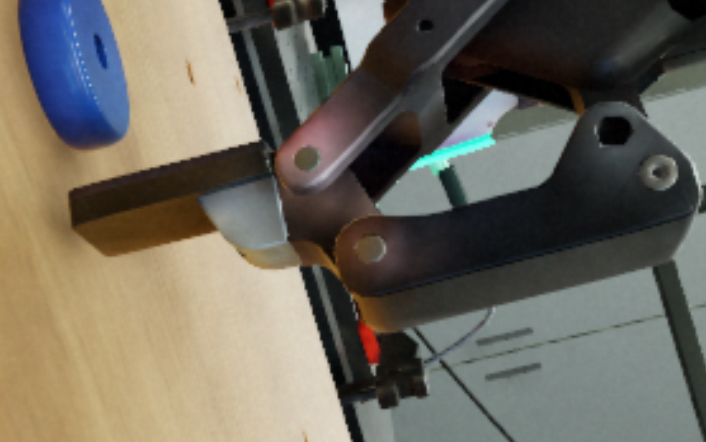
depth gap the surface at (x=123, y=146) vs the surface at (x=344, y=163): 8.3 centimeters
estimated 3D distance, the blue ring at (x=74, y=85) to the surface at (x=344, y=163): 5.6 centimeters
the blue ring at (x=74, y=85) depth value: 21.6 centimeters
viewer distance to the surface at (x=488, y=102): 79.5 centimeters
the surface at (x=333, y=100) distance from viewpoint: 20.1 centimeters
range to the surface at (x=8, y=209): 19.0 centimeters
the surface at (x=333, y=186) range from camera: 20.2 centimeters
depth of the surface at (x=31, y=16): 21.5 centimeters
